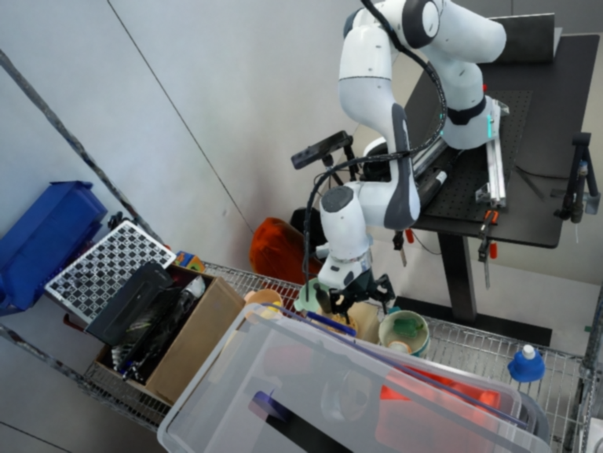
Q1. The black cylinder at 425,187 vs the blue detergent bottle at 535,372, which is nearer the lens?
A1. The blue detergent bottle

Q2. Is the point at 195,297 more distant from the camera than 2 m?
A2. No

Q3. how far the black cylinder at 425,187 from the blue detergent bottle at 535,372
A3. 0.61 m

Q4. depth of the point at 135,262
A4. 1.36 m

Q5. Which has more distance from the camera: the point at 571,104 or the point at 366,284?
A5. The point at 571,104

